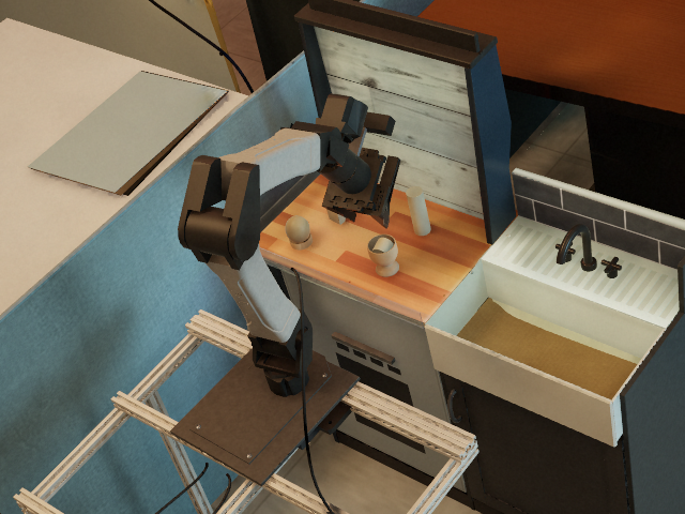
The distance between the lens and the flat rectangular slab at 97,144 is 7.6 ft.
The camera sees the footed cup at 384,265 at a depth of 7.1 ft.
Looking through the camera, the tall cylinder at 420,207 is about 7.2 ft away.
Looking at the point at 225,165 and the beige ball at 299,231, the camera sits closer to the point at 225,165.
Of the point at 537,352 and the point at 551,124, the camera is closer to the point at 537,352.
